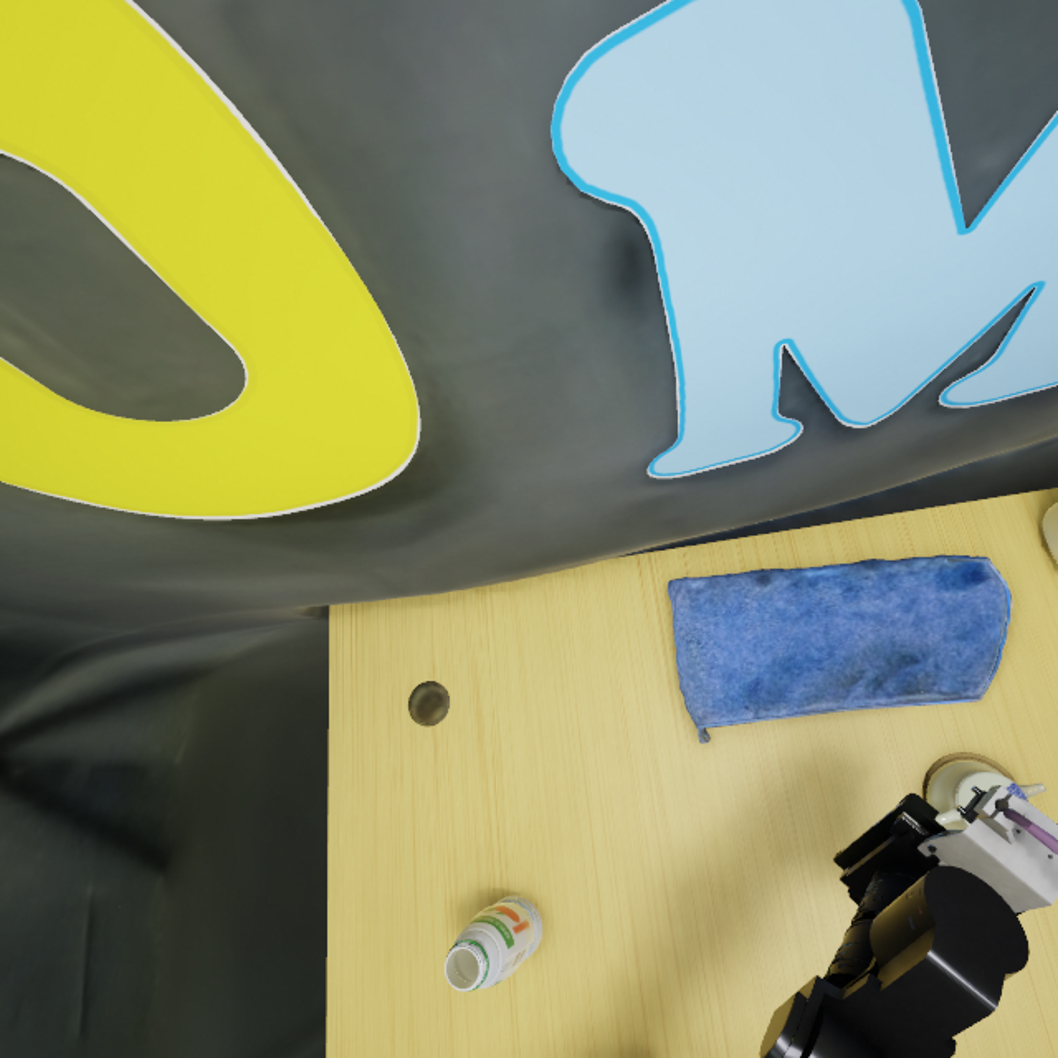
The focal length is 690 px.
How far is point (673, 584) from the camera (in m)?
0.87
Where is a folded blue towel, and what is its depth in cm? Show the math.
Pixel: (738, 620)
Endpoints: (676, 662), (1009, 623)
Size in the image = √((1009 − 676)² + (662 − 623)²) = 335 px
Physical size ≈ 37.5 cm
Depth = focal length × physical size / size in the image = 690 × 37.5 / 335 = 77.2 cm
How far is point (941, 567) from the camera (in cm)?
78.3
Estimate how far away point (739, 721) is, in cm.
79.1
